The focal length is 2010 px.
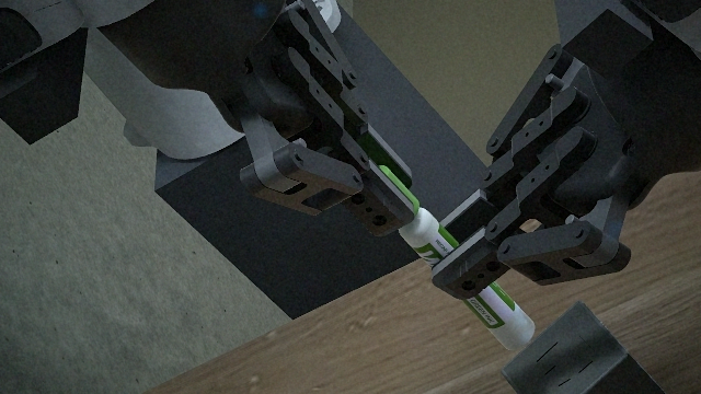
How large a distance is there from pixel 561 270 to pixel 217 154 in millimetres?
566

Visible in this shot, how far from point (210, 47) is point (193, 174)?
2.020 feet

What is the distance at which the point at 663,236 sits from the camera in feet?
3.480

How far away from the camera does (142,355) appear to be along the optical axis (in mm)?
2153

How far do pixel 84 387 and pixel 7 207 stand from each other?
0.660ft

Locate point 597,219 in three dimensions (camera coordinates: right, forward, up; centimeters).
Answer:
(10.2, 83.2, -0.9)

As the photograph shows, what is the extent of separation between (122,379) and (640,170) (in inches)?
52.58

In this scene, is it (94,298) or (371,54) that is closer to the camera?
(371,54)

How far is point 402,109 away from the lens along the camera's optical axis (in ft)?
4.863

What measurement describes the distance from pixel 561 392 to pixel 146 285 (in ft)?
4.291

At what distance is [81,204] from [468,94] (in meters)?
0.754

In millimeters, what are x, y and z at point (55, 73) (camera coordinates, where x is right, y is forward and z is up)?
(-117, 794, 49)

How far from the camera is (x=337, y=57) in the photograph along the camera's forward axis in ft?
2.886

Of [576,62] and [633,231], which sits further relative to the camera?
[633,231]

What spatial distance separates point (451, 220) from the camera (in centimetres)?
91.2

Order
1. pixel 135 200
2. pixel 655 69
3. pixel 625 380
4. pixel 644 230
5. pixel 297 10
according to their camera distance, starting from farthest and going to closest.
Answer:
pixel 135 200, pixel 644 230, pixel 625 380, pixel 297 10, pixel 655 69

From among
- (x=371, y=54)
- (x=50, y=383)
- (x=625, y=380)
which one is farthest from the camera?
(x=50, y=383)

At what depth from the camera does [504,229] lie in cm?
87.1

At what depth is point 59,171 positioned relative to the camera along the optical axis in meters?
2.166

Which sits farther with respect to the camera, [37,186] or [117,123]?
[117,123]

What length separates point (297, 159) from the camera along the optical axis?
79.1 cm

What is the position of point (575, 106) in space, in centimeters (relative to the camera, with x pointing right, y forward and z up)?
(9.7, 86.4, 3.9)

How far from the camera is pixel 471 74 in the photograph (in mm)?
2783
